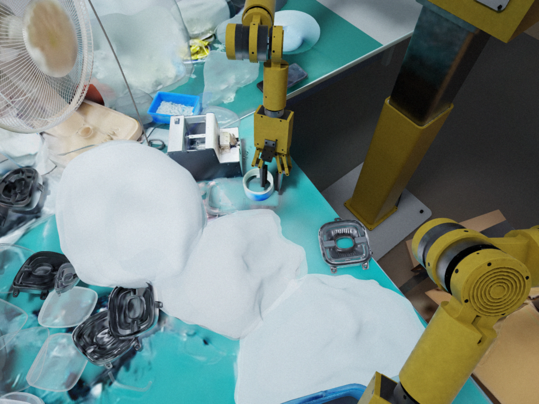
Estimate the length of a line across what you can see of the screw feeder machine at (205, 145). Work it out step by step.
True size ≈ 20.5 cm
Opposite edges: (167, 149), (241, 143)
Apparent size = √((241 − 167)² + (149 − 143)²) = 74 px
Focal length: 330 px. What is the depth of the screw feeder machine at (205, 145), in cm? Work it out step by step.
Depth = focal length × true size / apparent size = 330 × 20.5 / 74 = 91.4 cm
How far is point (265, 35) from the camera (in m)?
0.590
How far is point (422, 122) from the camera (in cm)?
99.8
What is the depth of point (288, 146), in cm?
77.9
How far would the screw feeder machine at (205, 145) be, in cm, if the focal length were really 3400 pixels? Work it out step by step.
Depth = focal length × true size / apparent size = 3400 × 20.5 / 74 = 941.9 cm
